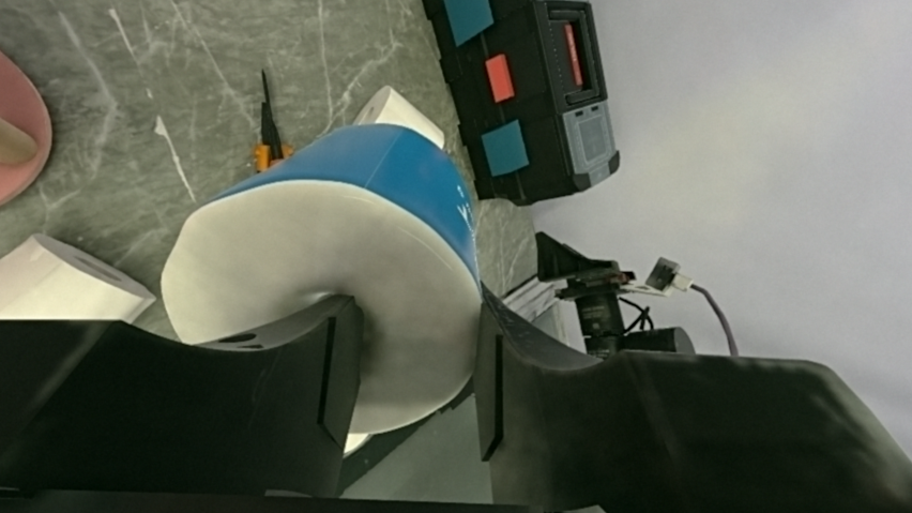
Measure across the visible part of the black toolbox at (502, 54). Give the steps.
Real size ≈ 26.5 cm
Opposite edges: (439, 66), (597, 38)
Apparent size = √((597 - 439)² + (66 - 38)²) = 160 px
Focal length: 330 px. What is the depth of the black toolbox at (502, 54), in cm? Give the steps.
Depth = focal length · real size / apparent size = 330 · 26.5 / 160 = 54.7 cm
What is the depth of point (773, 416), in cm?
2.8
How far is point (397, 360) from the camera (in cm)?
11.9
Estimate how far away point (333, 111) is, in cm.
49.0
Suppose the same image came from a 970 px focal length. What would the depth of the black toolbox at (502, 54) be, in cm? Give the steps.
Depth = focal length · real size / apparent size = 970 · 26.5 / 160 = 160.7 cm
